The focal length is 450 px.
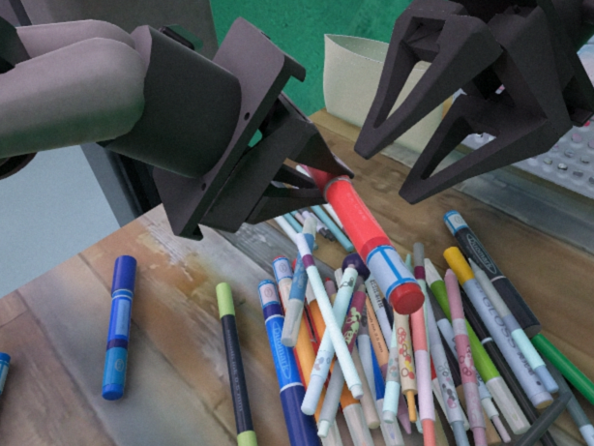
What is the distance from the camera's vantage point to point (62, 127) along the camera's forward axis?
0.533ft

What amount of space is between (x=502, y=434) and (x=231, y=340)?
20.2 centimetres

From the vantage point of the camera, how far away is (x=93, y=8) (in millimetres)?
396

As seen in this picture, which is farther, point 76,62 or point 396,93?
point 396,93

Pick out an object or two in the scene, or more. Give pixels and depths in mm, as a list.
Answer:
- green highlighter [499,397]: 308 mm
- blue marker [128,282]: 400 mm
- dark grey pen [529,439]: 283 mm
- coral lavender pen [424,405]: 276 mm
- red marker [341,197]: 252 mm

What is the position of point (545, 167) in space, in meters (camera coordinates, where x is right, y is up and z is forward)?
(0.240, 0.053, 0.435)

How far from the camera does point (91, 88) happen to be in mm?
164

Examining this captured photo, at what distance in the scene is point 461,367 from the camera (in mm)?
317

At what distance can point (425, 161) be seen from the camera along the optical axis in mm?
264

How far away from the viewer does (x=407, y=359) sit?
29.8 cm

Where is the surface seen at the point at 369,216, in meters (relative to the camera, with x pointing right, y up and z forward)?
(0.037, 0.004, 0.233)

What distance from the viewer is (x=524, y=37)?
19.7 cm

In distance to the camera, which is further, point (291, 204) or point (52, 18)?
point (52, 18)

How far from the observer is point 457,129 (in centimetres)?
27.0

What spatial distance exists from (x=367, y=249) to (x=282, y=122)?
7.2 centimetres

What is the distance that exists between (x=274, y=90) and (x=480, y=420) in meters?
0.243

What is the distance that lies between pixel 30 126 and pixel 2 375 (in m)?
0.282

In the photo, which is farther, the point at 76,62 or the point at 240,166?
the point at 240,166
